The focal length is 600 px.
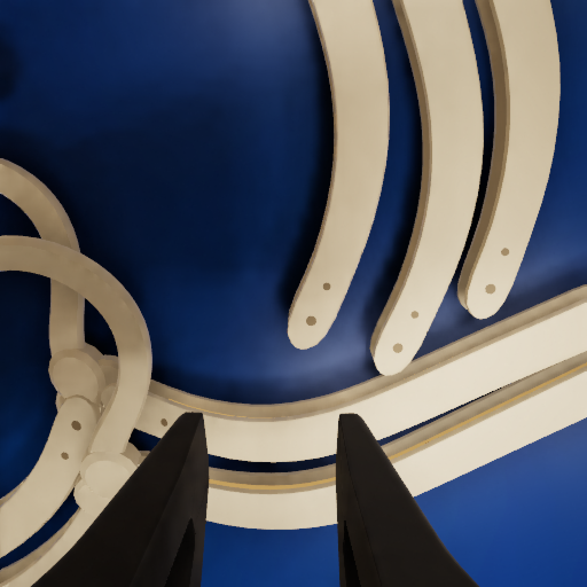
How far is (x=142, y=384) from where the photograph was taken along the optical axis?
13.1cm

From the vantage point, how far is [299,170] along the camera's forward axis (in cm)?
13.7

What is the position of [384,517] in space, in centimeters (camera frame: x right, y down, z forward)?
(1.0, 2.4, 6.3)

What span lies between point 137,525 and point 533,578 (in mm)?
142

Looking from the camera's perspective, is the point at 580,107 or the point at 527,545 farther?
the point at 527,545

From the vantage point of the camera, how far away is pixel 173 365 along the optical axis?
0.488 feet

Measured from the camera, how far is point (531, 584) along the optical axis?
16.5cm

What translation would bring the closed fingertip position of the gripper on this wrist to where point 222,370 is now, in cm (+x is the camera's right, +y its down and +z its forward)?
(-1.4, -0.4, 5.5)

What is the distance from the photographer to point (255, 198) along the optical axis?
5.45 inches

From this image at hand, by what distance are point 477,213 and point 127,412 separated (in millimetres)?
92

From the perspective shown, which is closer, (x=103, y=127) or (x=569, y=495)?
(x=103, y=127)

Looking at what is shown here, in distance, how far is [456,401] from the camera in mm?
140

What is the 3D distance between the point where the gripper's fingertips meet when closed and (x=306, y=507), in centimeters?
6.1

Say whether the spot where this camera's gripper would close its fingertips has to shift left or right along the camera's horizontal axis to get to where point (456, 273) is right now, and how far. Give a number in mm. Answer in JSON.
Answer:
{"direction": "right", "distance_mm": 42}

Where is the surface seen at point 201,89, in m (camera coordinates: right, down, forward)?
(-0.020, -0.045, 0.133)

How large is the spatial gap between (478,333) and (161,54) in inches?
3.82

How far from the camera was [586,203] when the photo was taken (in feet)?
0.46

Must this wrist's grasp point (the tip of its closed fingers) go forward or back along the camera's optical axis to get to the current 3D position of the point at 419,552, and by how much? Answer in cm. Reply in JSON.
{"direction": "back", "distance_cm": 3.6}

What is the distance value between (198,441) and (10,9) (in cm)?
10.4

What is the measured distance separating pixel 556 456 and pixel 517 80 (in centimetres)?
9.5

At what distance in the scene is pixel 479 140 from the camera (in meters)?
0.12

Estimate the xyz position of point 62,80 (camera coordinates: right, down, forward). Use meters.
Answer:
(-0.051, -0.047, 0.132)

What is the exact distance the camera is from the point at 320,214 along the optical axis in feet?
0.46

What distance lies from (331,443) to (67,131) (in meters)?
0.09
